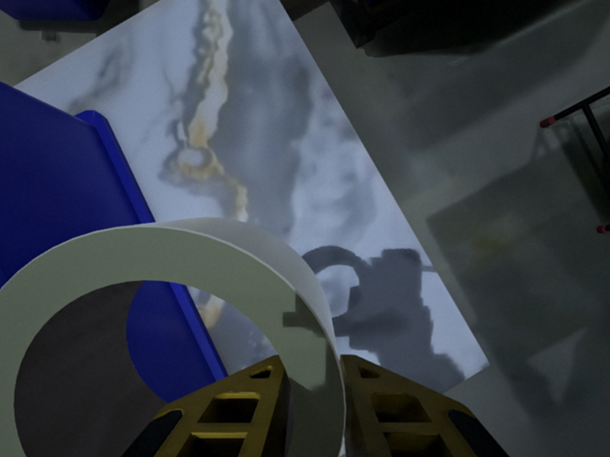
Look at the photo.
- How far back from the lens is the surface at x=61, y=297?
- approx. 78 mm
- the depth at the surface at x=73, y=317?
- approx. 91 mm
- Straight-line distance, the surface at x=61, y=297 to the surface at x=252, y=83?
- approx. 360 mm
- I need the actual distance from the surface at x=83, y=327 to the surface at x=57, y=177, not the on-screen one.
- approx. 237 mm
